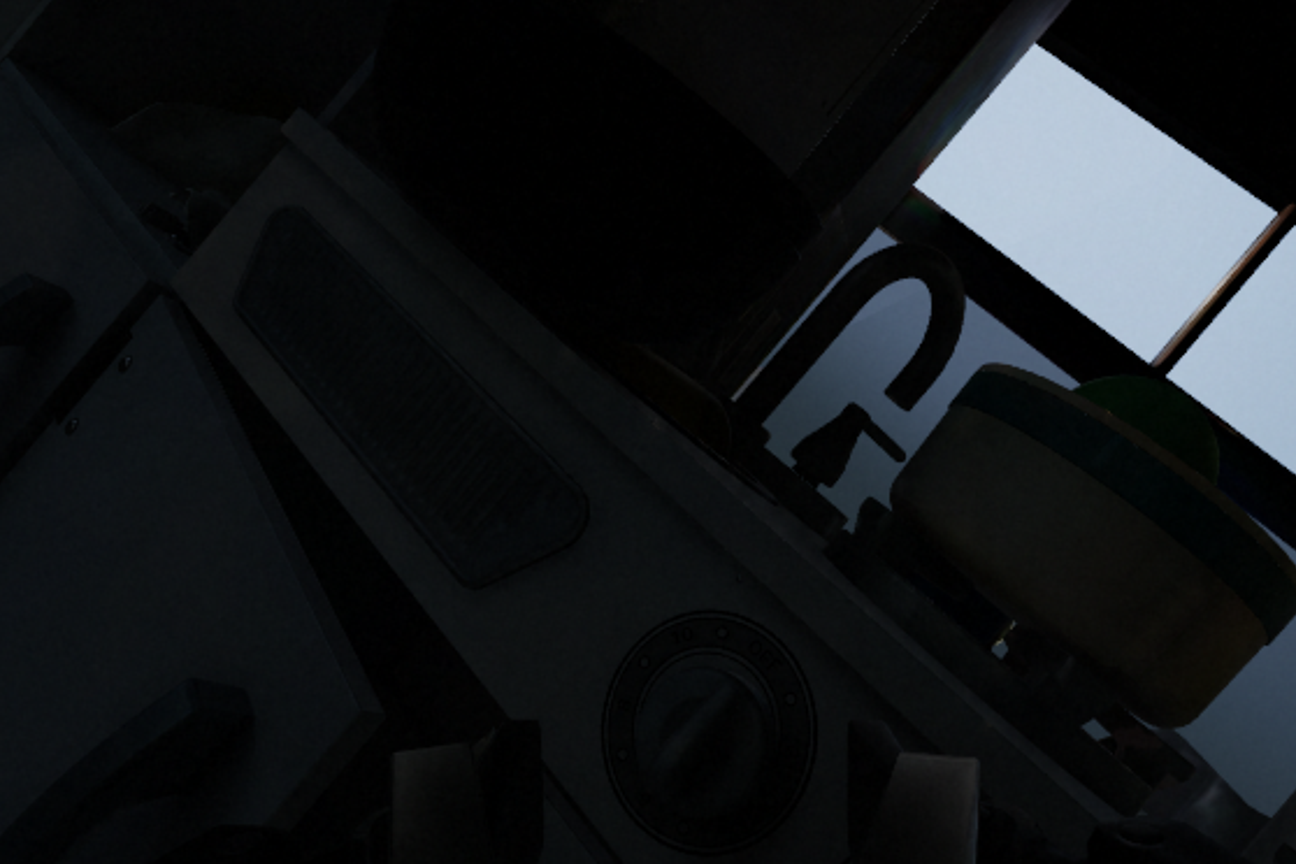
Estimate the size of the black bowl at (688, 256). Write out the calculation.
True size: about 14.1 cm
Opposite edges: (376, 54), (735, 315)
Apparent size = sqrt((735 - 376)^2 + (315 - 54)^2) = 444 px
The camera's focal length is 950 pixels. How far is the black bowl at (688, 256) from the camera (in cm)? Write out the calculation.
Depth = focal length * true size / apparent size = 950 * 14.1 / 444 = 30.2 cm
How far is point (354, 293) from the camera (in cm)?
33.8
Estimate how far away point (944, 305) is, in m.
0.551
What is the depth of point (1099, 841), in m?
0.107
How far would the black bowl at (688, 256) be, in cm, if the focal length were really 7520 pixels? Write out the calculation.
Depth = focal length * true size / apparent size = 7520 * 14.1 / 444 = 238.8 cm
